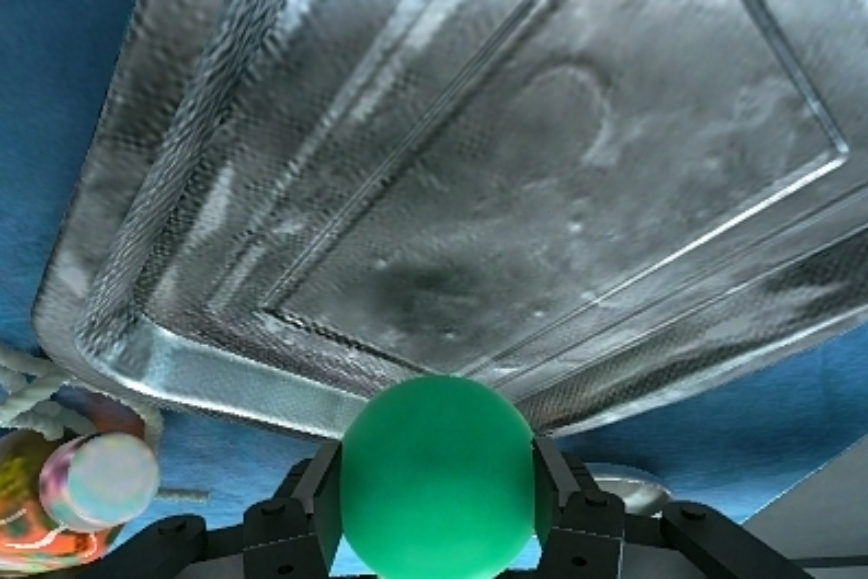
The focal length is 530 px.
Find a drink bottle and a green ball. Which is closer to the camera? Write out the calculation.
Drink bottle: at (1, 538), depth ≈ 21.6 cm
Green ball: at (463, 498), depth ≈ 12.9 cm
Compare the depths: 12.9 < 21.6
Answer: green ball
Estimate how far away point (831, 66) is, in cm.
10.8
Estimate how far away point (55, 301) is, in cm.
14.1
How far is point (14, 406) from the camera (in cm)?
18.5
